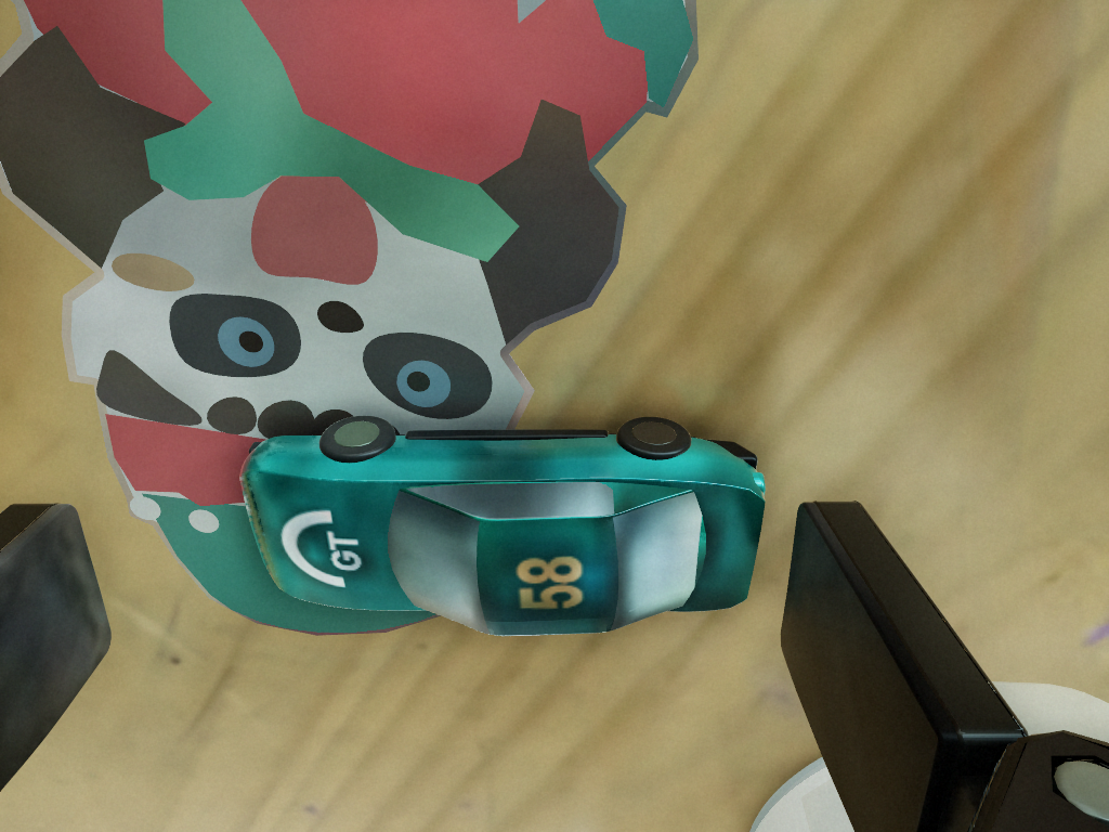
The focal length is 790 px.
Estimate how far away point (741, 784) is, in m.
0.157
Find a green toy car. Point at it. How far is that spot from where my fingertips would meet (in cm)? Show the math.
Where the fingertips would meet: at (454, 520), depth ≈ 11.0 cm
Green toy car: at (551, 550), depth ≈ 9.7 cm
Ahead = object depth - fingertip depth = 9.7 - 11.0 = -1.3 cm
Right of the fingertips ≈ 1.4 cm
Down from the fingertips ≈ 0.2 cm
Distance = sqrt(ahead^2 + right^2 + down^2) = sqrt((-1.3)^2 + 1.4^2 + 0.2^2) = 1.9 cm
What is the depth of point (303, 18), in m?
0.083
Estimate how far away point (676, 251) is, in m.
0.097
